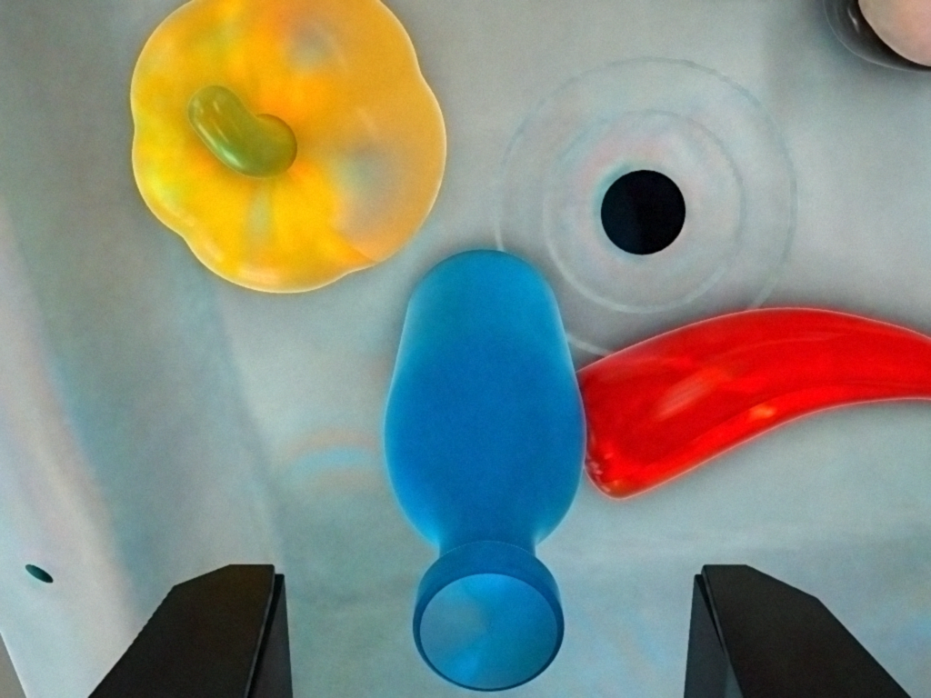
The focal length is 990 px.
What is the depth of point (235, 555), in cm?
21.0
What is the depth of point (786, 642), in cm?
9.1
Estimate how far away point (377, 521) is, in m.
0.227
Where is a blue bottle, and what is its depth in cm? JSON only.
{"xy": [509, 355], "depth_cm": 14.7}
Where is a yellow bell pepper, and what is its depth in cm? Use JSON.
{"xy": [231, 144], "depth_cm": 12.6}
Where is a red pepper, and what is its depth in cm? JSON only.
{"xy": [685, 423], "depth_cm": 18.8}
